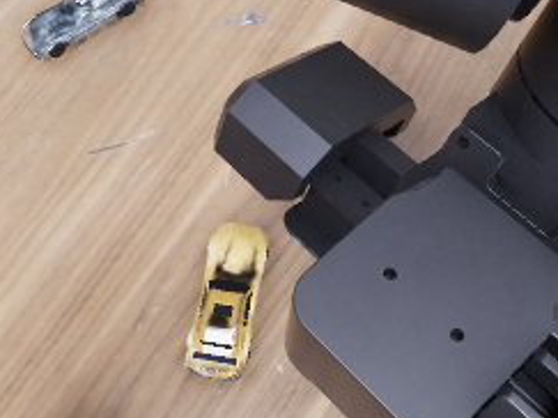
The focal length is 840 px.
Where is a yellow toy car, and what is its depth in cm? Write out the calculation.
Pixel: (230, 343)
Opposite edges: (213, 378), (241, 223)
Apparent size = √((241 − 213)² + (378 − 223)²) = 158 px
Physical size ≈ 7.7 cm
Distance = focal length × physical size / apparent size = 840 × 7.7 / 158 = 40.9 cm
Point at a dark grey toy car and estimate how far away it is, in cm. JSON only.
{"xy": [65, 14], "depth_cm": 48.6}
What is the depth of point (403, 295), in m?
0.194
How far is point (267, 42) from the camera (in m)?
0.480
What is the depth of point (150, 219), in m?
0.434
